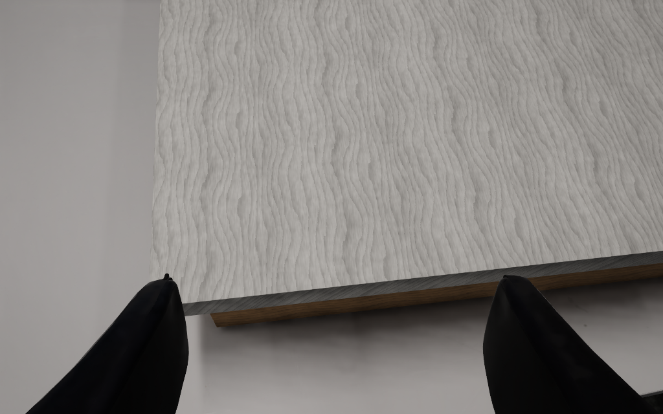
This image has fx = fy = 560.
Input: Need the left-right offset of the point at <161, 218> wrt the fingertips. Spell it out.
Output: ten centimetres to the left
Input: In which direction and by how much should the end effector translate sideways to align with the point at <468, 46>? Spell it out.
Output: ten centimetres to the right
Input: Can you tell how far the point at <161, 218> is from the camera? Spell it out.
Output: thirty-two centimetres
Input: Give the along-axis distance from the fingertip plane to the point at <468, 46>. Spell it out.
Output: thirty-one centimetres
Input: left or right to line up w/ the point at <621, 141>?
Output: right
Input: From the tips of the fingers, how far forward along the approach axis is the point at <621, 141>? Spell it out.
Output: twenty-four centimetres
